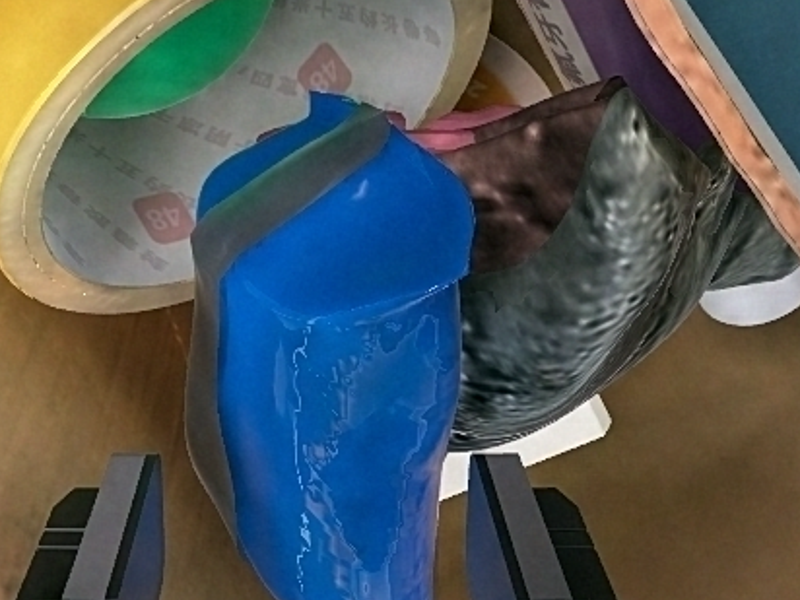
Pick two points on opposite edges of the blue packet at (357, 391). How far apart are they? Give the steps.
True size ≈ 4.6 cm
Edge pixels: (186, 376), (457, 401)
Size in pixels = √((457 − 186)² + (401 − 376)²) = 272 px
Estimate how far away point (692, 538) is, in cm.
26.7
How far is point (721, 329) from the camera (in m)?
0.309
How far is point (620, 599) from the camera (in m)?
0.266
